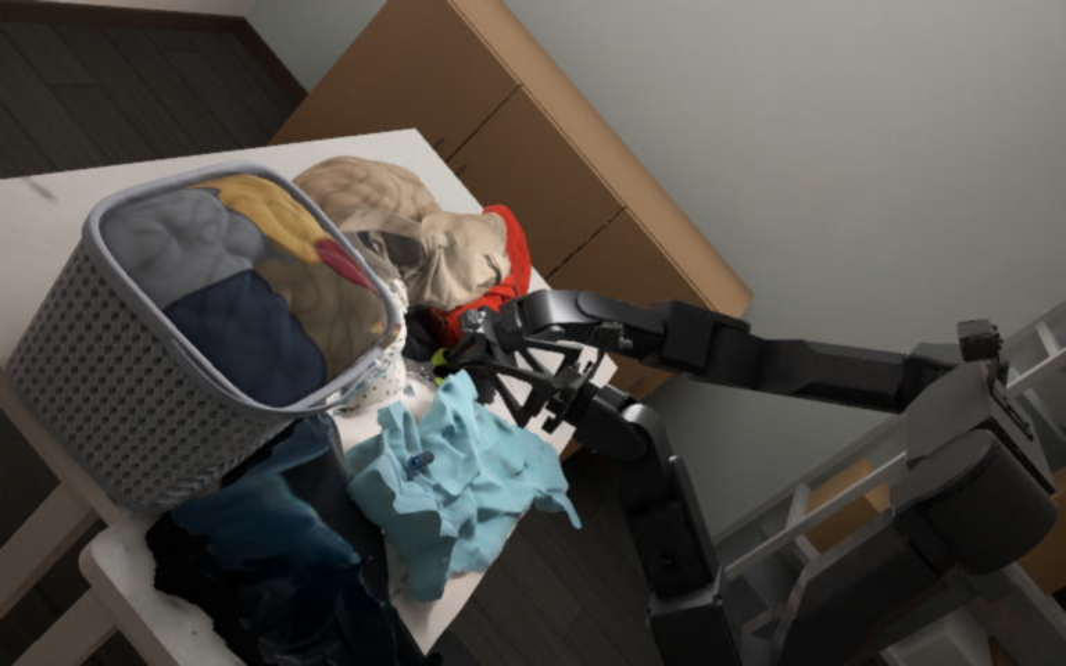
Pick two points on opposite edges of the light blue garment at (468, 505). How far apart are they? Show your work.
Actual size ~ 21.8 cm
Edges: (423, 415), (495, 557)
Size in the image = sqrt((495 - 423)**2 + (557 - 415)**2) = 159 px
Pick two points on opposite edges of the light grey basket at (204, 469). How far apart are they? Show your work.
Actual size ~ 38.5 cm
Edges: (61, 446), (320, 210)
Size in the image = sqrt((320 - 61)**2 + (446 - 210)**2) = 350 px
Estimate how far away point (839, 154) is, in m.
2.86
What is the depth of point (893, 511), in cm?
106.2
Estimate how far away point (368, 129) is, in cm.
283.0
